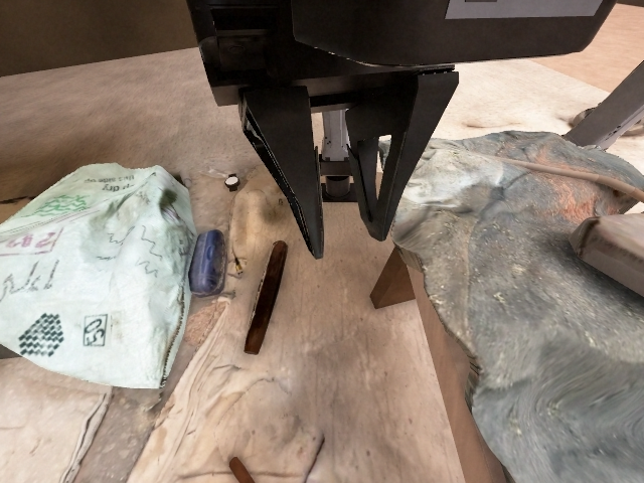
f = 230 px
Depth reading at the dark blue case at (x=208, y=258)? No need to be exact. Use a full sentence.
The dark blue case at (x=208, y=258) sits 49 cm from the camera.
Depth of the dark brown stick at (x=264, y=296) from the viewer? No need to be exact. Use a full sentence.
The depth of the dark brown stick at (x=264, y=296) is 43 cm.
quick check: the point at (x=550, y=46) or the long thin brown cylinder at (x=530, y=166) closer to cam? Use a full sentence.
Comparing the point at (x=550, y=46) and the long thin brown cylinder at (x=530, y=166), the smaller distance from the camera belongs to the point at (x=550, y=46).
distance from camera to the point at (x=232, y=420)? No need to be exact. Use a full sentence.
Looking through the camera, the point at (x=232, y=420) is about 35 cm away.
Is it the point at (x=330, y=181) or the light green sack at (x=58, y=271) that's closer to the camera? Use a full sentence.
Of the light green sack at (x=58, y=271) and the point at (x=330, y=181), the one nearer the lens is the light green sack at (x=58, y=271).
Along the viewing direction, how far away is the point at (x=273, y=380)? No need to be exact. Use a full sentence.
Measured from the camera, the point at (x=273, y=380) is 37 cm away.
